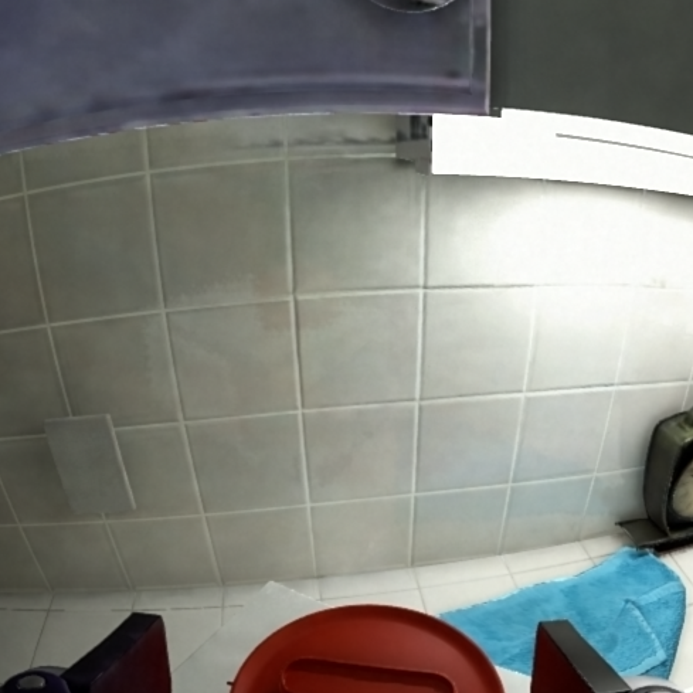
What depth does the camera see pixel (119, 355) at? roughly 0.468 meters
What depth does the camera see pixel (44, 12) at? roughly 0.112 meters
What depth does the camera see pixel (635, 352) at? roughly 0.531 meters
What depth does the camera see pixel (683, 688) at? roughly 0.405 meters
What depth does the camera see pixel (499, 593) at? roughly 0.562 meters
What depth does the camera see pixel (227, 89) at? roughly 0.129 meters
